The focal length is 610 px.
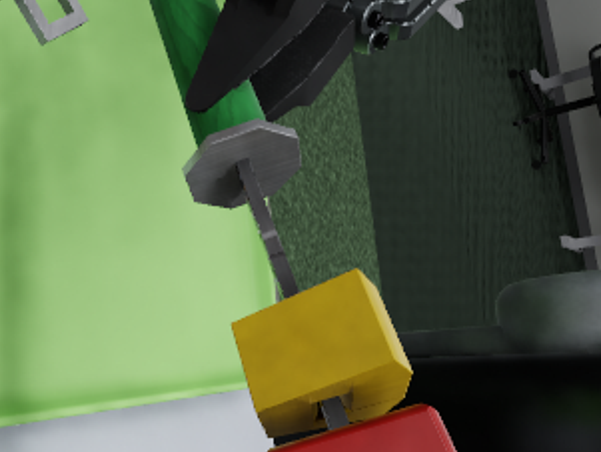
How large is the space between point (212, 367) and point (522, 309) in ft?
0.852

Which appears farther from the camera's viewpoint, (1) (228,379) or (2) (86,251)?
(1) (228,379)

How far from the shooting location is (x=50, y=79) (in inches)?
11.08

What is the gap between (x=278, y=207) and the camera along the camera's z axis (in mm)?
1620

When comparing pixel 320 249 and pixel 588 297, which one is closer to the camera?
pixel 588 297

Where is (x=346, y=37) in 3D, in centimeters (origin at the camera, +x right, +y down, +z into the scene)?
(1.2, -5.5, 18.5)

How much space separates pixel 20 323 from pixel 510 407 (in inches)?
14.39

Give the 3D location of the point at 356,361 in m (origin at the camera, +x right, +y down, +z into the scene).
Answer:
(0.009, 0.023, 0.107)

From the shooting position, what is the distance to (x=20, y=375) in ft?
0.781

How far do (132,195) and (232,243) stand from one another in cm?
8.7

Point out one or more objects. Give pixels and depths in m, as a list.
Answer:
- yellow block (310, 325): 0.113 m
- green-handled utensil (226, 173): 0.146 m

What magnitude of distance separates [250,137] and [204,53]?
0.030 metres

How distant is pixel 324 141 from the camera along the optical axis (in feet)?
6.270

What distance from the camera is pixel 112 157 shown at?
12.12 inches

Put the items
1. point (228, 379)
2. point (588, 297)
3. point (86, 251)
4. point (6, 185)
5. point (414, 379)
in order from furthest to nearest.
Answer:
point (414, 379)
point (588, 297)
point (228, 379)
point (86, 251)
point (6, 185)

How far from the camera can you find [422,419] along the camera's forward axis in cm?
10.3

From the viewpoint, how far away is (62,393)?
252 mm

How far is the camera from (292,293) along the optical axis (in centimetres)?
12.7
